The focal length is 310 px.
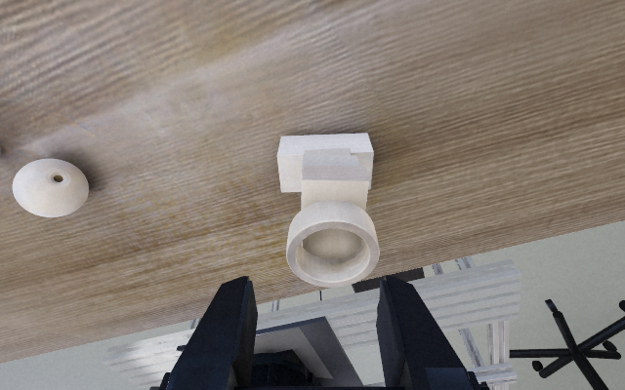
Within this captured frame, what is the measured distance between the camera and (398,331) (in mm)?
99

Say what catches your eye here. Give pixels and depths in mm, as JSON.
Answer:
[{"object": "flat wooden block", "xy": [344, 189], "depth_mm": 139}, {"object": "light wooden ring", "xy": [343, 273], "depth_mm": 153}, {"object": "light wooden ball", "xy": [44, 178], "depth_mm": 206}]

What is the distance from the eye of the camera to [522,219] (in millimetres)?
268

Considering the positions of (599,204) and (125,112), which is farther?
(599,204)

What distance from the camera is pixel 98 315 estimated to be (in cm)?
34.7

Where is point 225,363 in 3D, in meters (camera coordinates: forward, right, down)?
(0.089, -0.025, 0.048)

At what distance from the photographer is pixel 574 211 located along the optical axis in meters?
0.26

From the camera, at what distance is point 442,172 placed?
241 millimetres

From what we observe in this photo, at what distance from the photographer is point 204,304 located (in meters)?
0.34

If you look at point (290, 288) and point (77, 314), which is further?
point (77, 314)

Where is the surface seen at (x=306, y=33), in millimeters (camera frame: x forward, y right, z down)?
(186, -4, -96)

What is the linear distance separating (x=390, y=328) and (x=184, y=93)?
7.39 inches

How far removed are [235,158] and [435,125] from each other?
0.15 metres

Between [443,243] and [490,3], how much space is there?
0.19m

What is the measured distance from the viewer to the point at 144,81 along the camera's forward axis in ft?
0.66

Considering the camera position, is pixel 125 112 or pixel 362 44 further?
pixel 125 112

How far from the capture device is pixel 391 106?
0.21 meters

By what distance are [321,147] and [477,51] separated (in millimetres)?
112
